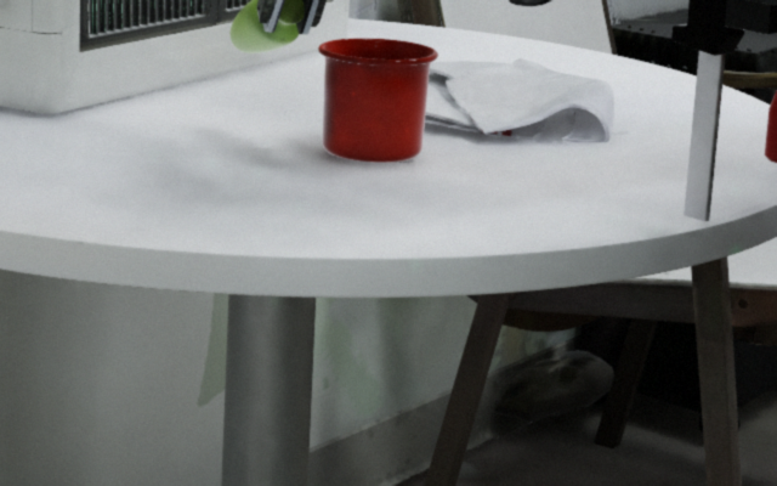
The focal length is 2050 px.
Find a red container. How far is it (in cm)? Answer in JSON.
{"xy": [386, 129], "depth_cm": 156.0}
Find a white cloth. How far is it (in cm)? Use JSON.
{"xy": [508, 112], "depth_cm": 169.8}
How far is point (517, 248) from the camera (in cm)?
136.5
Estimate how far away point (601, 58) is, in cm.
204.8
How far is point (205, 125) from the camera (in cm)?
166.5
